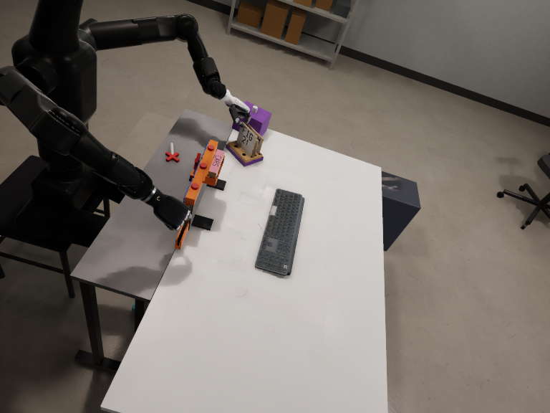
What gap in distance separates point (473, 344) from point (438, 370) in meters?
0.349

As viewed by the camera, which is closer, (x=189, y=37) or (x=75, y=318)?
(x=189, y=37)

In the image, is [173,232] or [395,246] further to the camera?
[395,246]

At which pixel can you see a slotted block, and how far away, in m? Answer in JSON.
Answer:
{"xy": [240, 152], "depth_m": 1.677}

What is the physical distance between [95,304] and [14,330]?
0.685 meters

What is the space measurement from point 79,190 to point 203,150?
0.517m

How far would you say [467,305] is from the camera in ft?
8.202

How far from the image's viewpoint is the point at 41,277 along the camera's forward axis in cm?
188.1

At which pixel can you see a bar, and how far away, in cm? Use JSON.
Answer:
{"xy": [219, 153], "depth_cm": 135.3}

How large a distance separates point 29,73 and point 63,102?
0.136m

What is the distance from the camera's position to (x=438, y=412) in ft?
6.420

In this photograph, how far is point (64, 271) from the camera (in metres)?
1.682

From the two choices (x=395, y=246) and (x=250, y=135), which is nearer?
(x=250, y=135)

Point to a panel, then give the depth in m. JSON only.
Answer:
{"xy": [202, 168], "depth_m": 1.340}

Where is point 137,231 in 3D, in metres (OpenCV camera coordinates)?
(-0.469, 0.084, 1.303)

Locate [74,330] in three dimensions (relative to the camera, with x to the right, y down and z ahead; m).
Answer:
(-0.917, 0.569, 1.757)

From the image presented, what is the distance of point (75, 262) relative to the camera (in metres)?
1.979

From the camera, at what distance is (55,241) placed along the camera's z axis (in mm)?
1536

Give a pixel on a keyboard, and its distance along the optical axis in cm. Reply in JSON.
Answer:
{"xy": [286, 203], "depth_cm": 156.6}

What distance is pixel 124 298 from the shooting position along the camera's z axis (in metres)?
1.920

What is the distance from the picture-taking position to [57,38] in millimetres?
1096
